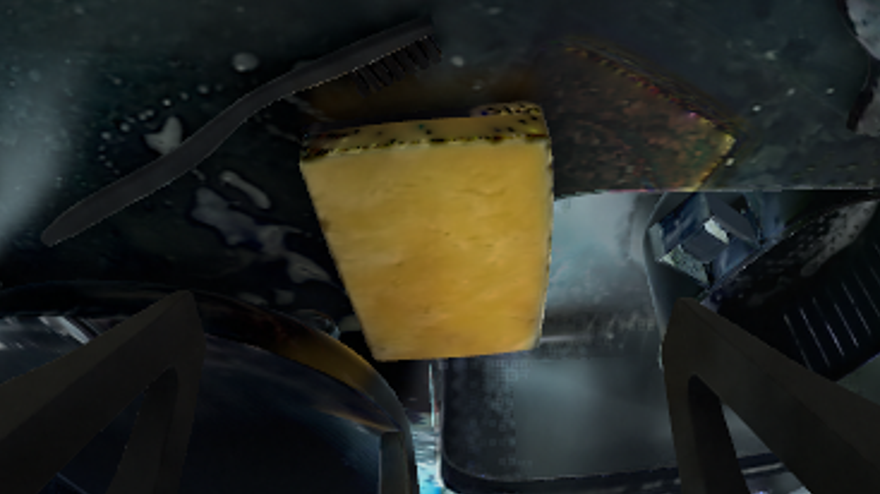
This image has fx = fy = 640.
Prompt: Estimate how much forward motion is left before the fingertips come level with the yellow sponge near 382,195.
Response: 8.3 centimetres

Prompt: Would you say the black cleaning brush is less than 14 centimetres from the gripper's fingertips?
Response: yes

Prompt: What's the left-right separation from the fingertips to the yellow sponge near 382,195?
Response: 1.6 centimetres left

Prompt: left/right distance from the fingertips to the spot at pixel 384,173
Response: 1.5 centimetres left

Prompt: What's the sideways correction so the jaws line up with the spot at pixel 610,245?
Response: 13.4 centimetres right

